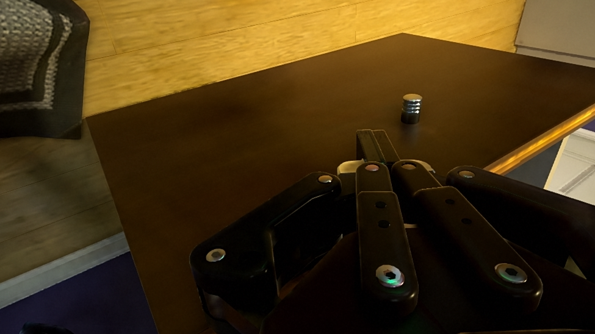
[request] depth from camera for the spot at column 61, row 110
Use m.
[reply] About 0.883 m from the camera.
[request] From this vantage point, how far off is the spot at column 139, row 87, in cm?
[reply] The camera is 97.2 cm from the spot at column 139, row 87.
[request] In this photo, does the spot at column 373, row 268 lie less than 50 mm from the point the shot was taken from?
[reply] No.
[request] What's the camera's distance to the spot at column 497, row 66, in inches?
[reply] About 11.6 in.
